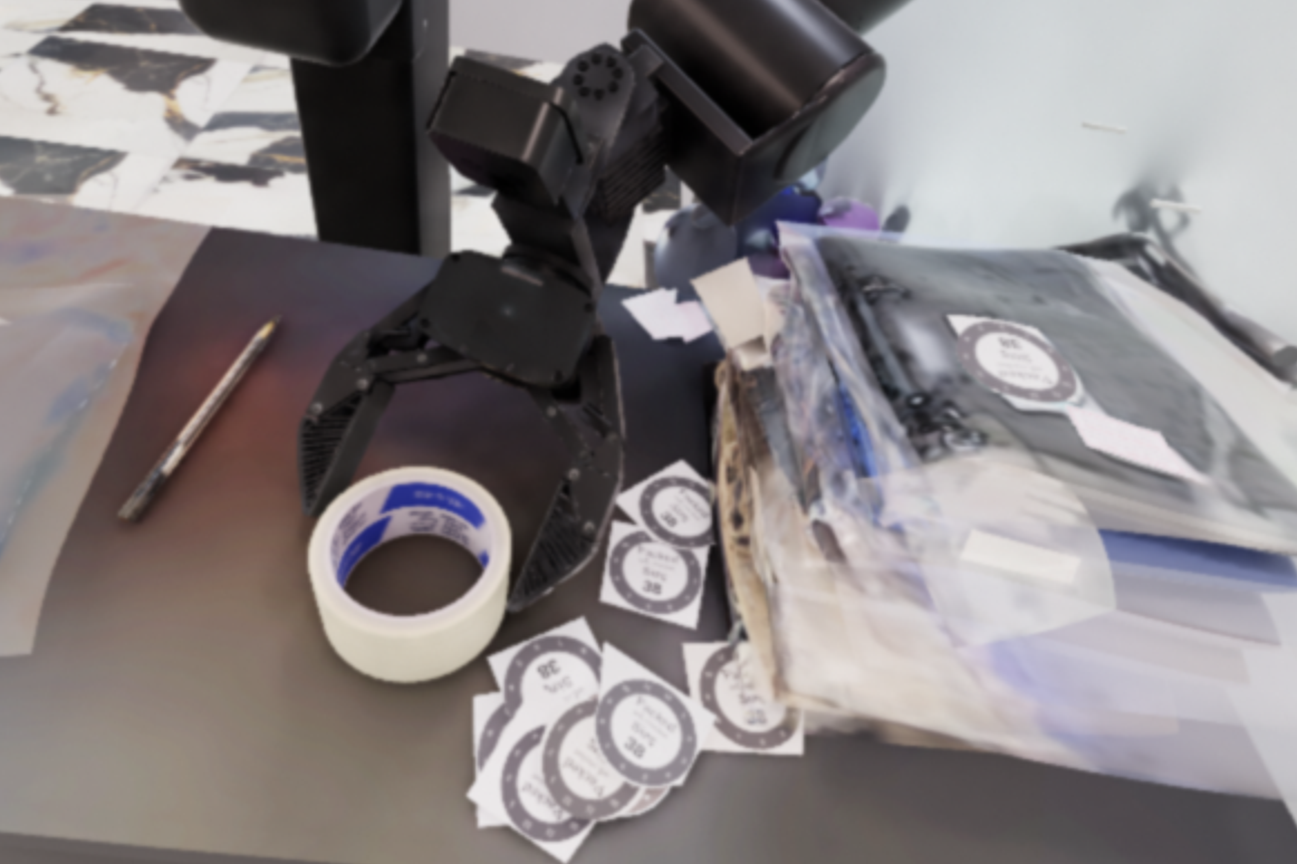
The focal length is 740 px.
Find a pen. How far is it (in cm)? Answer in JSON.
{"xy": [148, 487], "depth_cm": 39.1}
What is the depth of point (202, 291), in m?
0.510
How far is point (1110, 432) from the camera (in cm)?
33.1
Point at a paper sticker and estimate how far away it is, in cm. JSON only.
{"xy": [514, 764], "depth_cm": 32.4}
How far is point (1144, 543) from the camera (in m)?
0.327
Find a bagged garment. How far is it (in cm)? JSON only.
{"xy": [1039, 436], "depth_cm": 31.5}
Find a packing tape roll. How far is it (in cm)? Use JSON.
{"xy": [349, 514], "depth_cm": 35.5}
